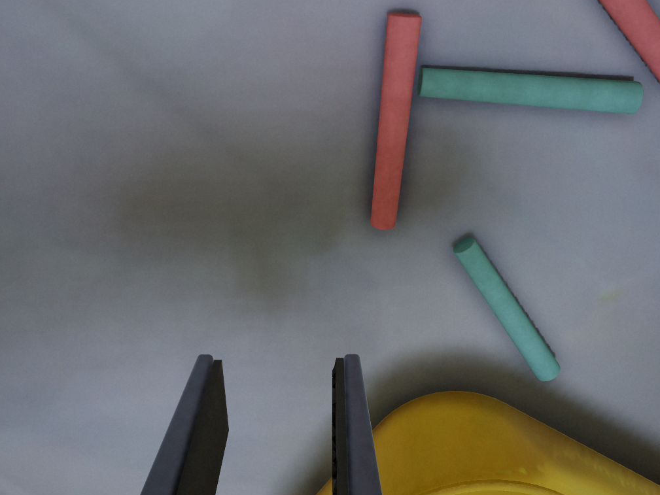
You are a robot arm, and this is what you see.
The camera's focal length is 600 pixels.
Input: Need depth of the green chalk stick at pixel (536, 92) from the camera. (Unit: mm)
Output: Estimated at 194 mm.
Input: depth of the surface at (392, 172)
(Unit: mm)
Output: The depth is 206 mm.
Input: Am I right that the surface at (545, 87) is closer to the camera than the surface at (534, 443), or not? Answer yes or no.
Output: Yes
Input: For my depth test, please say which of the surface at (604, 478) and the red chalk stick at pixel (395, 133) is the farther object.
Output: The surface at (604, 478) is farther.
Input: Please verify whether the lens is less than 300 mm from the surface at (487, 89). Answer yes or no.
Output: Yes
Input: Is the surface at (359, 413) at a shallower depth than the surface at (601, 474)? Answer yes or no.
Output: Yes
